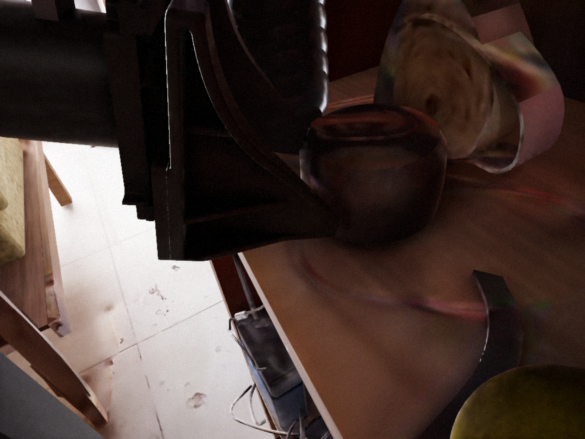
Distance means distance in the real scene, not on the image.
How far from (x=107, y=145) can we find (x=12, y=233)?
1250mm

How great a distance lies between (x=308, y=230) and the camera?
18.7 cm

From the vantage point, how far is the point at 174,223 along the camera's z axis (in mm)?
148

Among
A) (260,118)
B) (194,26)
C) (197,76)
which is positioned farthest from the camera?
(260,118)

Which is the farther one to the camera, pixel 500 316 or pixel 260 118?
pixel 260 118

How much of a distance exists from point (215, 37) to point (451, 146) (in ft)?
0.482

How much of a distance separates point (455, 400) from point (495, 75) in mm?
150

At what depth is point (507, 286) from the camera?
177 mm

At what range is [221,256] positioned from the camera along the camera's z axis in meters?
0.170

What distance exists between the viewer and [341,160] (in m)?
0.183

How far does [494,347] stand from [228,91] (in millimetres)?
147

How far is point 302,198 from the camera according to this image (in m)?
0.172

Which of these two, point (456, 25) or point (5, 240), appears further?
point (5, 240)

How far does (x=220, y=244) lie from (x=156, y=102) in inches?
2.60

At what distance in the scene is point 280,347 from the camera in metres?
0.451

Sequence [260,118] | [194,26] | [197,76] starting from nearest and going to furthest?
[194,26]
[197,76]
[260,118]

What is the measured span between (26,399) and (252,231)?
68.4 centimetres

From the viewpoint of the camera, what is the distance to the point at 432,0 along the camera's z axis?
0.638 feet

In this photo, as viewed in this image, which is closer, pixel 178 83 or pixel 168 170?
pixel 178 83

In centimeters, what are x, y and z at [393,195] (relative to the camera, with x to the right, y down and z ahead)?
(4.9, -1.1, 18.0)

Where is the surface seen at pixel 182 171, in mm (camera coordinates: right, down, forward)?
(-39, -17, 134)

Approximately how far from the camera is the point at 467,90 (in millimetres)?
198

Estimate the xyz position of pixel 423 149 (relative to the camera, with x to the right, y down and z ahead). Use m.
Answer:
(0.064, -0.034, 0.183)
